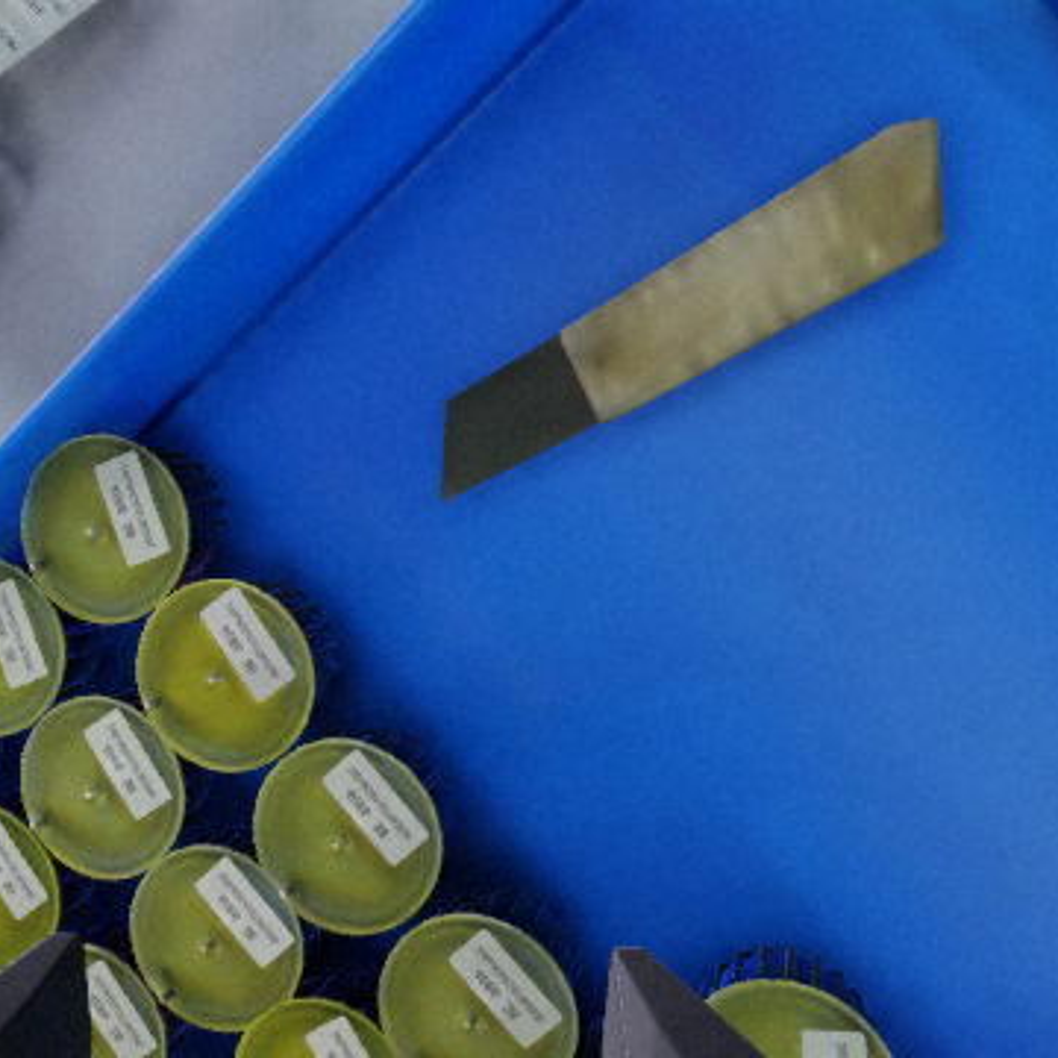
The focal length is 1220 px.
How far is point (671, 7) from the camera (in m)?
0.215
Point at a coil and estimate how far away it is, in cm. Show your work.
Position in the image: (221, 686)
Opposite edges: (179, 752), (281, 582)
Size in the image = √((281 − 179)² + (752 − 582)²) = 198 px
Actual size ≈ 3.8 cm
Distance from the camera = focal length × actual size / size in the image = 1220 × 3.8 / 198 = 23.4 cm
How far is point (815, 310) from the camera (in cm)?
20.9
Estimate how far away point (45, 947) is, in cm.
10.4
